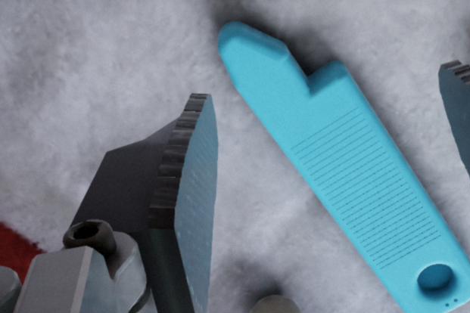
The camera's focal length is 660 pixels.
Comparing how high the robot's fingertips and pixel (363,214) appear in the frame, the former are higher.
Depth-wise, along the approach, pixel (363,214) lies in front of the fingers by 8.4cm.
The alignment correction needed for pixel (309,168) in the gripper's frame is 0.3cm to the right and 5.8cm down.
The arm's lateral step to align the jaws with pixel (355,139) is 1.9cm to the right.
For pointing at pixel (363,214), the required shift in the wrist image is down.
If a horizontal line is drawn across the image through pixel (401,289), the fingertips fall above it.
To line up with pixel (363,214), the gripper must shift right.
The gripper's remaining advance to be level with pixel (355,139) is 8.4cm.
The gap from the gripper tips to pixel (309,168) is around 10.1cm.
